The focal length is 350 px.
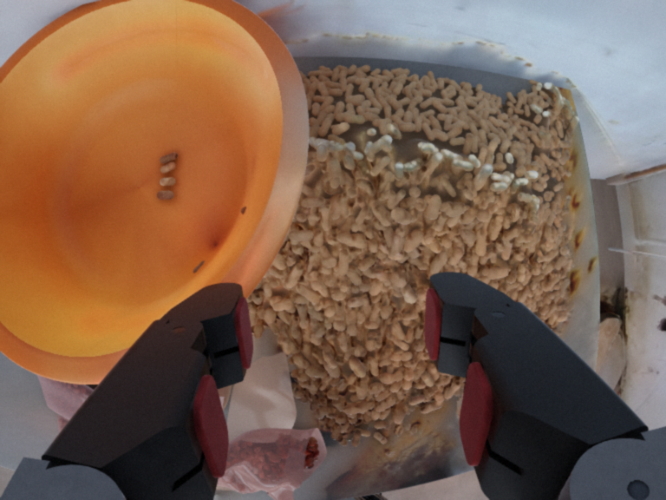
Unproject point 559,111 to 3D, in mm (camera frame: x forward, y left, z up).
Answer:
(564, -464, 283)

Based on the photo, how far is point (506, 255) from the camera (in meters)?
0.454

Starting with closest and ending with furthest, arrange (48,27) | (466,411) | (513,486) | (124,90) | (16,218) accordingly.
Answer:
1. (513,486)
2. (466,411)
3. (48,27)
4. (16,218)
5. (124,90)

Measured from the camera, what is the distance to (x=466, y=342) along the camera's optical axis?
0.149 meters

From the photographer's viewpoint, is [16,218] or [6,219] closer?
[6,219]

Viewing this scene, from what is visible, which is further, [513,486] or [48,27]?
[48,27]

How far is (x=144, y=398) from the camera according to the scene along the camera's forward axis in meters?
0.086

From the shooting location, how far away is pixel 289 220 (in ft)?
1.063

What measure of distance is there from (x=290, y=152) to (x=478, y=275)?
321mm

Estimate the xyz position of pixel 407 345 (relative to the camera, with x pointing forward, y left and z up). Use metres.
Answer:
(0.474, -0.106, -0.137)

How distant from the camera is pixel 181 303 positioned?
16.5 cm

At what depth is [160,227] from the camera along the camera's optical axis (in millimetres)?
491

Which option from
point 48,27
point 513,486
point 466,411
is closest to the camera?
point 513,486

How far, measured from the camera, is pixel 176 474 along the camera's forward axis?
0.076 m

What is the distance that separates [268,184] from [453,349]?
252mm

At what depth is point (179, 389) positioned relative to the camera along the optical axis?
92 millimetres

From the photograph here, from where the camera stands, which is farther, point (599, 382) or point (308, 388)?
point (308, 388)

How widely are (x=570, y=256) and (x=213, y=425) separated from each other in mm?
681

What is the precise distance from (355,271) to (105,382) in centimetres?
37.2

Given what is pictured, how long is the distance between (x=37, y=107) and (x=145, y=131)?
0.639ft

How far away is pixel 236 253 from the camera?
1.089ft

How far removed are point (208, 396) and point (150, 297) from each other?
426 mm

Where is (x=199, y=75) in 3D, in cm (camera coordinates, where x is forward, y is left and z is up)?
(46.3, 20.8, 27.1)
